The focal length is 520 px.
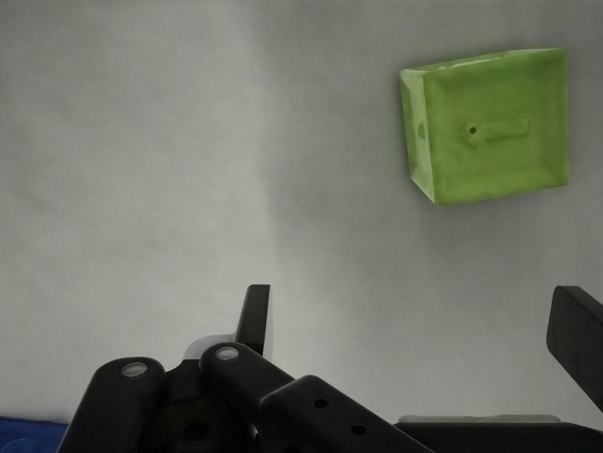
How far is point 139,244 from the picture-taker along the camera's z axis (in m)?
0.28

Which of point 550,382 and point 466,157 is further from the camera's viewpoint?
point 550,382

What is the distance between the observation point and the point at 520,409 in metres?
0.31

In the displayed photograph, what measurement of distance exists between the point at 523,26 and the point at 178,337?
0.781 feet

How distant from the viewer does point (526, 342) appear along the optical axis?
0.963 ft

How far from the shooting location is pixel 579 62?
24.7 centimetres

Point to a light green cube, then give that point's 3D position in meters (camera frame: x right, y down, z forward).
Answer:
(462, 121), at (0.064, -0.041, 0.205)

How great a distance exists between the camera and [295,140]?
25.9cm

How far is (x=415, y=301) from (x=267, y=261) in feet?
0.28

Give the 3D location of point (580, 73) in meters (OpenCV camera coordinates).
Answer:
(0.134, -0.073, 0.249)

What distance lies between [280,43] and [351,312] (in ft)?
0.48

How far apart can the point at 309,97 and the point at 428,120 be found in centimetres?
7.1

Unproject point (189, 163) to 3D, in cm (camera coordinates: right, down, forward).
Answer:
(-5.6, -3.2, 26.3)

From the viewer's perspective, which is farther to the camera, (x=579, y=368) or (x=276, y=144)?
(x=276, y=144)

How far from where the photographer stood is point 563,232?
0.897 feet

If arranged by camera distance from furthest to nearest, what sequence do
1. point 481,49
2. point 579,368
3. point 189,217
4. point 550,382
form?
1. point 550,382
2. point 189,217
3. point 481,49
4. point 579,368

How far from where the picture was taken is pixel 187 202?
0.27 m

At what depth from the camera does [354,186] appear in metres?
0.27
